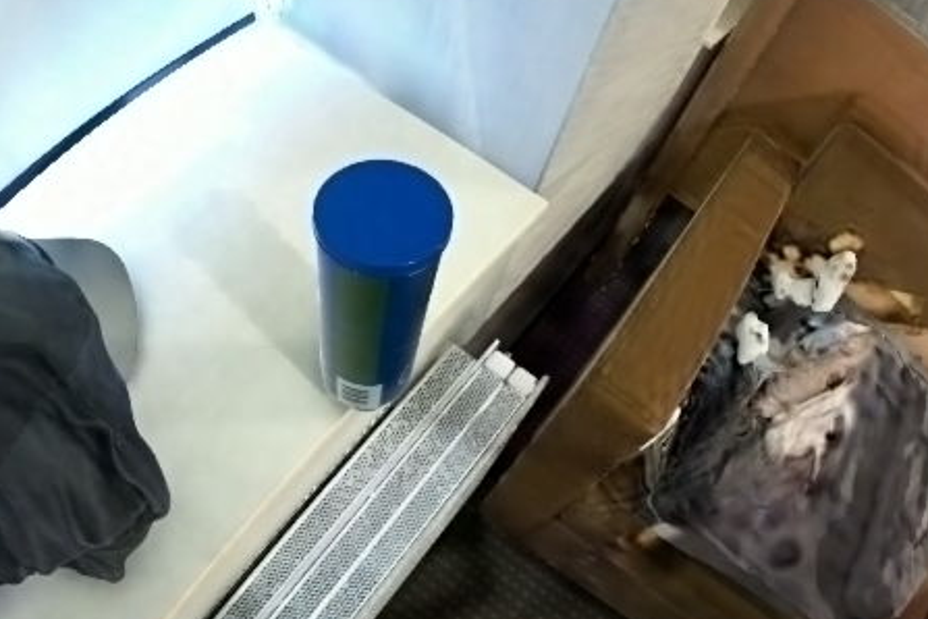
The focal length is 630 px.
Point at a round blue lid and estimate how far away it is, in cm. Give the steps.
Location: (351, 204)
Edge pixels: (311, 219), (452, 219)
Size in the image = 452 − 311 = 141 px
Real size ≈ 7.7 cm
Depth = focal length × real size / size in the image = 630 × 7.7 / 141 = 34.4 cm
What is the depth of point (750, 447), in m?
0.821
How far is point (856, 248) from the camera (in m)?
0.929
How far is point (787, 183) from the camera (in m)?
0.911
